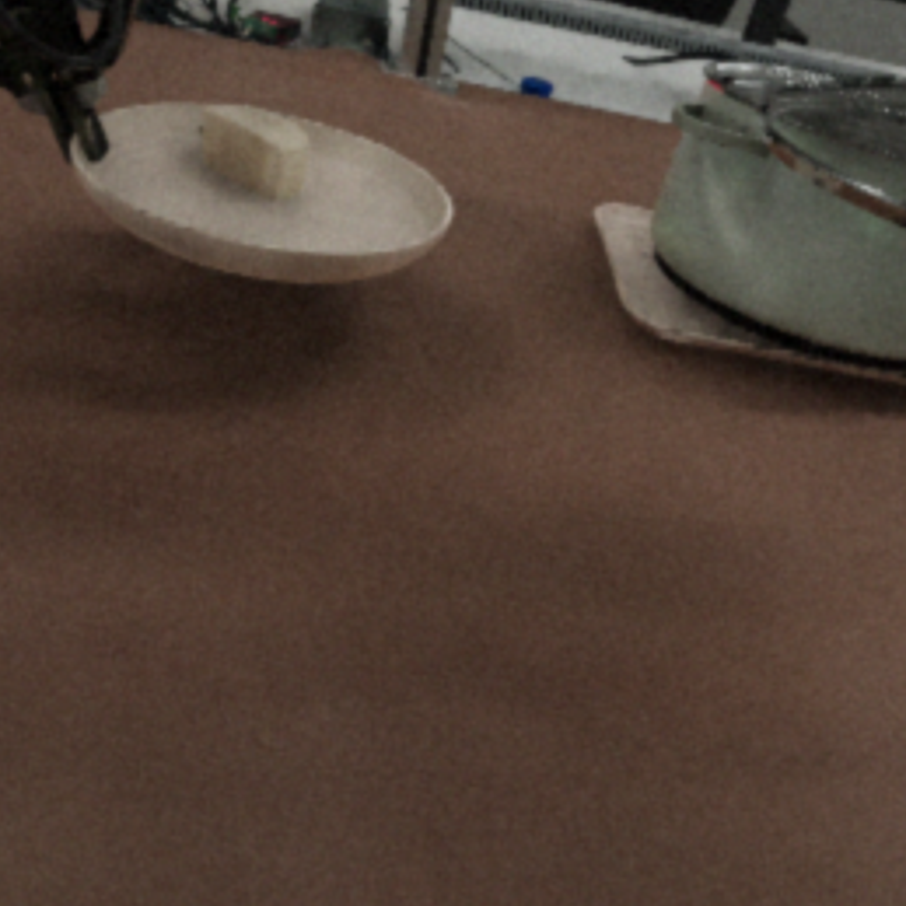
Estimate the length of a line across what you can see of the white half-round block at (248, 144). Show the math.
True size ≈ 6.5 cm
Edges: (203, 122), (307, 174)
Size in pixels = √((307 − 203)² + (174 − 122)²) = 116 px
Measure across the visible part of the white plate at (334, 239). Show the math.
True size ≈ 19.2 cm
Edges: (77, 172), (450, 219)
Size in pixels = √((450 − 77)² + (219 − 172)²) = 376 px
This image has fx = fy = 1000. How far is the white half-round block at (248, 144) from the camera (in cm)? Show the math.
Distance = focal length × true size / size in pixels = 1000 × 6.5 / 116 = 56.0 cm
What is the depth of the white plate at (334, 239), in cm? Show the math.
Distance = focal length × true size / size in pixels = 1000 × 19.2 / 376 = 51.1 cm
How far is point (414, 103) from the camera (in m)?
0.972
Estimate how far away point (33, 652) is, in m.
0.349
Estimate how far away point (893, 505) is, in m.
0.554
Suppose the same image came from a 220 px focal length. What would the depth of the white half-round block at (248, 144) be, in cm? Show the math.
Distance = focal length × true size / size in pixels = 220 × 6.5 / 116 = 12.3 cm
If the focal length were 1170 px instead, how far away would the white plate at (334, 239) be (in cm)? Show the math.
Distance = focal length × true size / size in pixels = 1170 × 19.2 / 376 = 59.7 cm
